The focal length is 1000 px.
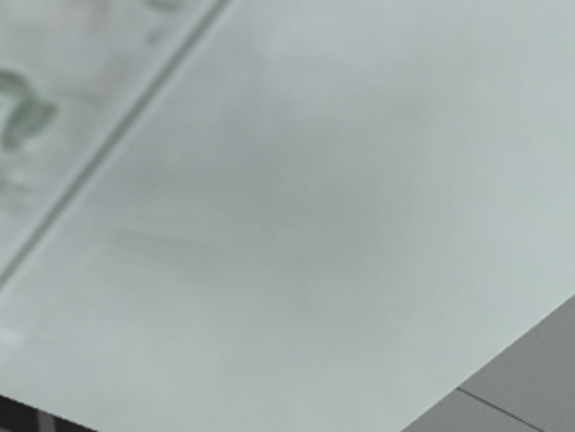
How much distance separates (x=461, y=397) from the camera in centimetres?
149.6

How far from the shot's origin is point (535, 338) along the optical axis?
140.4 centimetres

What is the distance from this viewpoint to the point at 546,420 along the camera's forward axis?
1534 mm

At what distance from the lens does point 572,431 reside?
5.095ft

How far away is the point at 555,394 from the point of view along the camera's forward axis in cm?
149.0

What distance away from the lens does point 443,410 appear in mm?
1518
